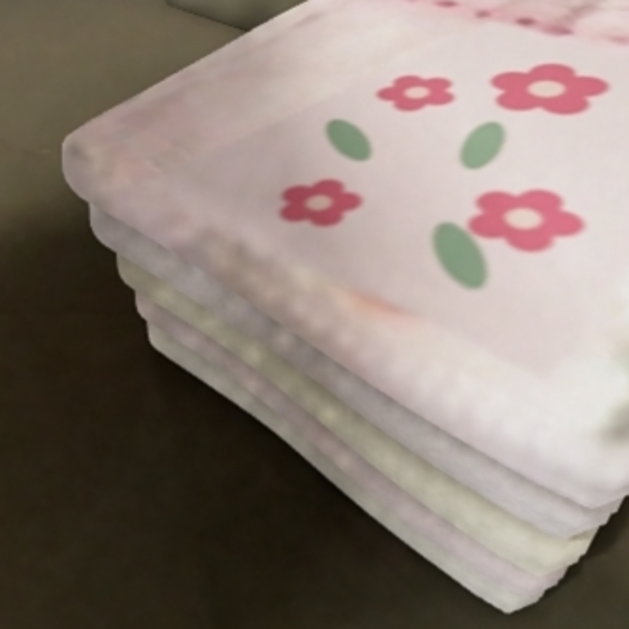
Need depth of the surface at 187,236 from the camera. Give it in mm. Answer in JSON.
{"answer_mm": 196}

I'd like to know how much farther the surface at 458,119 is than the surface at 437,311 from where the camera is. Give it in mm. Answer in JSON.
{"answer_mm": 73}

Tell me if the surface at 272,130 is beyond 100mm from the camera. Answer in JSON.
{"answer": true}

Checking: how far is the surface at 437,311 from the surface at 272,130 in mm? Answer in JSON.
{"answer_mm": 119}

How far into the scene is the surface at 522,8, counting from the camera in mm? Answer in JSON.
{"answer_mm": 289}

If I'm looking through this camera, how far away is the surface at 511,223 in mm? Answer in JSON.
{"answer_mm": 173}

